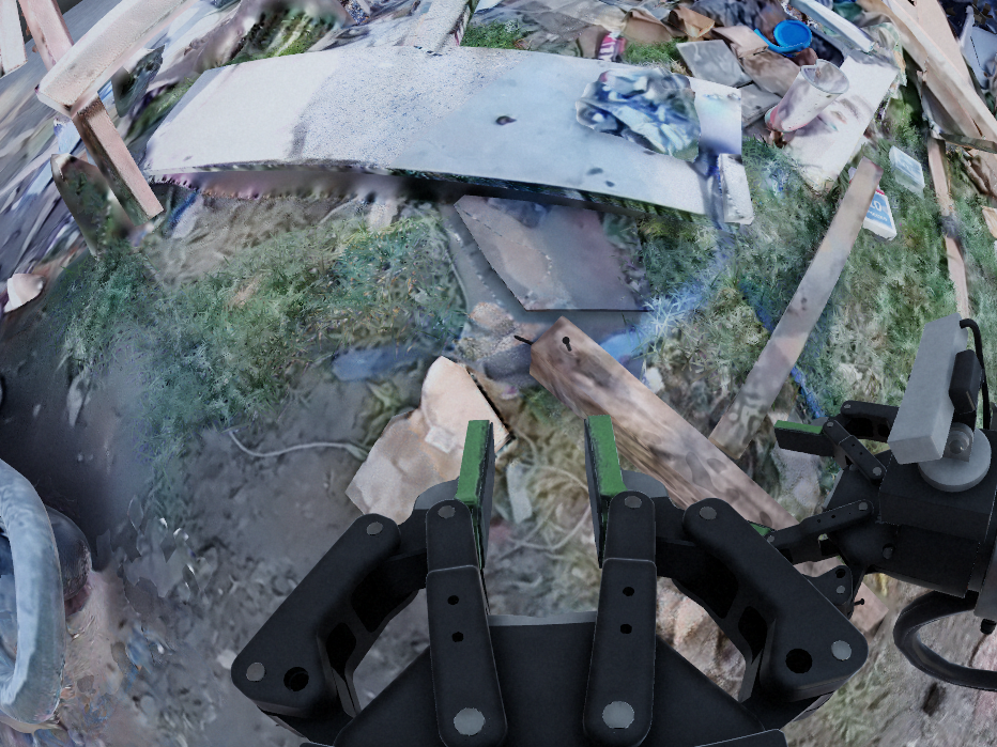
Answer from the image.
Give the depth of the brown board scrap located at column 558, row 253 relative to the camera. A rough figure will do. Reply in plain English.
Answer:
Somewhere near 44 cm.
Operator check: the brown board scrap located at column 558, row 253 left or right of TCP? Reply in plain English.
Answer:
Easy: right.
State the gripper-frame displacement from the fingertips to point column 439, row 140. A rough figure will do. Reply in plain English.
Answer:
The fingertips need to go 10 cm left, 10 cm up and 38 cm forward.
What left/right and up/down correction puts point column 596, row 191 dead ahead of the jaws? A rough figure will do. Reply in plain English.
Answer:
Shift it 6 cm right and 4 cm up.
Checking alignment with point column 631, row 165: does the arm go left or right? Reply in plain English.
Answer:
Pretty sure it's right.
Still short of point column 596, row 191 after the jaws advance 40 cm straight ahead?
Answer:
no
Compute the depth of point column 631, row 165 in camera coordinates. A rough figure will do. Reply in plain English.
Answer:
Depth: 42 cm.
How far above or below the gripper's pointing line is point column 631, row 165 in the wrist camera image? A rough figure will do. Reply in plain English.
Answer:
It's 7 cm up.
